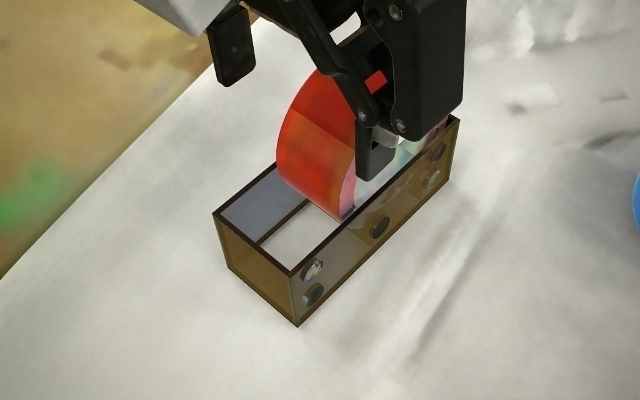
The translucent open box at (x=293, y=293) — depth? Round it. around 14 inches
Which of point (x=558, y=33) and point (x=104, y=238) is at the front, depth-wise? point (x=104, y=238)
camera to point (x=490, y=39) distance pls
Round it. around 21 inches
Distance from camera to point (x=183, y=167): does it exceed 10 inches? yes
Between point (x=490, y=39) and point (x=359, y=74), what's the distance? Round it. around 12 inches
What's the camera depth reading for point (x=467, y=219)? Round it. around 17 inches
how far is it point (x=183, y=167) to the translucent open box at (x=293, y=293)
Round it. around 6 inches
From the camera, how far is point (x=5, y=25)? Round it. around 22 inches
